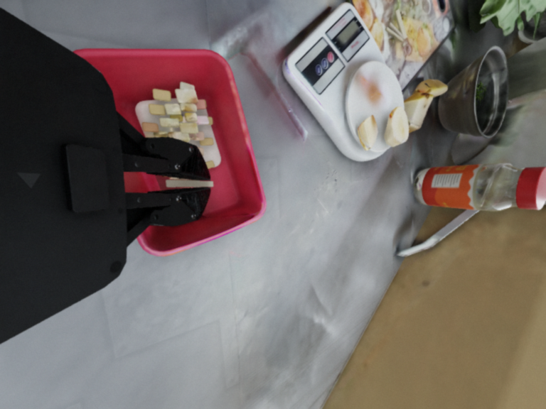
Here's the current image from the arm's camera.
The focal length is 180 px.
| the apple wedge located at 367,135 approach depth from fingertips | 111 mm |
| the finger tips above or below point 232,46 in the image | below |
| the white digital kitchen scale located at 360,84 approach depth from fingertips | 126 mm |
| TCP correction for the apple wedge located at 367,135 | right by 216 mm, then up by 78 mm |
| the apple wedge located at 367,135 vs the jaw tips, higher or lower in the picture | higher |
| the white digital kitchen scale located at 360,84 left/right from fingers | right by 207 mm |
